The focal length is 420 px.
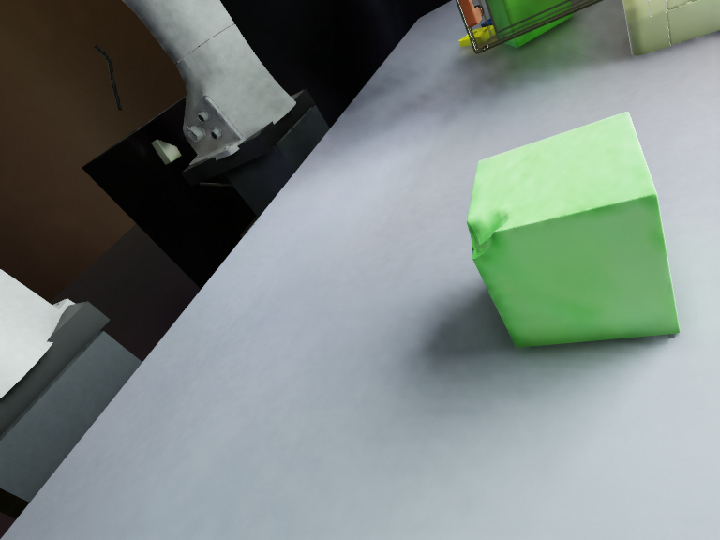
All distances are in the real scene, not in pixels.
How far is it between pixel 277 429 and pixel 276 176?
557 millimetres

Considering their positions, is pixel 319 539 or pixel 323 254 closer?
pixel 319 539

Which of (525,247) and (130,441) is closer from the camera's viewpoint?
(525,247)

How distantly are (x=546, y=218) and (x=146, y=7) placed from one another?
661 millimetres

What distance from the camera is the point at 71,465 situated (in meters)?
0.26

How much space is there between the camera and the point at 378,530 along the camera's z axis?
0.13 meters

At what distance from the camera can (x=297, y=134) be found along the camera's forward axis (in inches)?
26.93

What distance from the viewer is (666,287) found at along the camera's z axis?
0.12 metres

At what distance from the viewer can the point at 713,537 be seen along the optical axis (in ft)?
0.31

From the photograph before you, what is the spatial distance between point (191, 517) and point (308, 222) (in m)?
0.23

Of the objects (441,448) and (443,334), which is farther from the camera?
(443,334)

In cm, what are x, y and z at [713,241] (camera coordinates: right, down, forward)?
(12.3, -1.0, 14.8)

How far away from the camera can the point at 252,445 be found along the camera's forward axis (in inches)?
7.42

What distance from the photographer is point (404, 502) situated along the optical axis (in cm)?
13.5

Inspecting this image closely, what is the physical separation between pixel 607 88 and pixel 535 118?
0.141 ft

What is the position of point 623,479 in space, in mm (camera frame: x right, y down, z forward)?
(68, 54, 110)

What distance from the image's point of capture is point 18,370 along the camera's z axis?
0.36 meters
